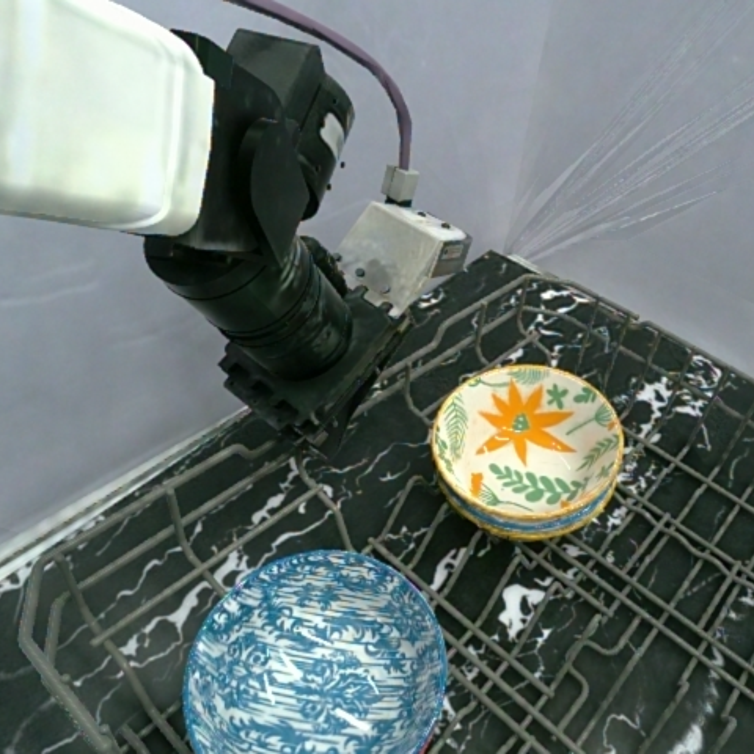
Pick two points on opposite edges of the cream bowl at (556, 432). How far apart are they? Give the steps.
Actual span ≈ 12.2 cm
Edge pixels: (444, 401), (609, 484)
Span in the image = √((609 − 444)² + (484 − 401)²) = 185 px
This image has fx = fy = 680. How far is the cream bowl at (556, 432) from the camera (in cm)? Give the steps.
Depth = focal length × actual span ÷ span in the image = 680 × 12.2 ÷ 185 = 44.8 cm
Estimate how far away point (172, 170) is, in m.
0.186
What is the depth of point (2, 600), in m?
0.405
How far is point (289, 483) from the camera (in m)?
0.496
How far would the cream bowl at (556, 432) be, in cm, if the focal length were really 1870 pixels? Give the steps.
Depth = focal length × actual span ÷ span in the image = 1870 × 12.2 ÷ 185 = 123.3 cm
